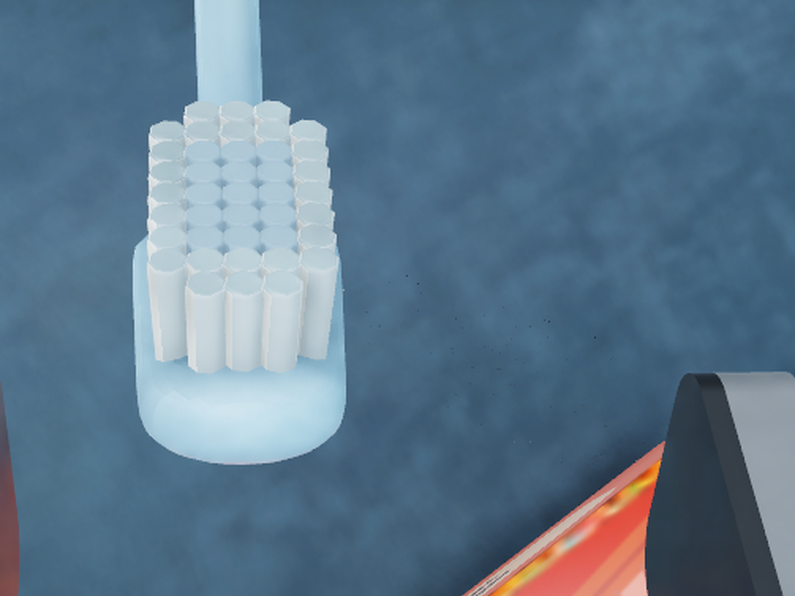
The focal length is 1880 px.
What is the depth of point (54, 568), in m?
0.394
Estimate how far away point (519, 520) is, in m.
0.397
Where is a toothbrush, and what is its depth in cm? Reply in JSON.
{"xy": [203, 375], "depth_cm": 13.3}
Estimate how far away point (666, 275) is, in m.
0.403
